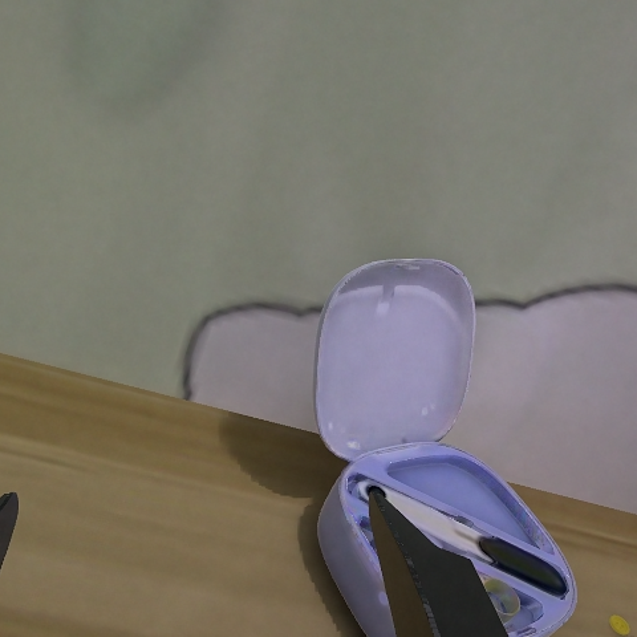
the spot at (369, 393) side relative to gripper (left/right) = right
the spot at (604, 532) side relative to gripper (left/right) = right
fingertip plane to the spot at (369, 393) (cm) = 21.4
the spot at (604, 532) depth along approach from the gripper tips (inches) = 9.1
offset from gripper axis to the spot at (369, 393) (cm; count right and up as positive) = (9.3, -7.9)
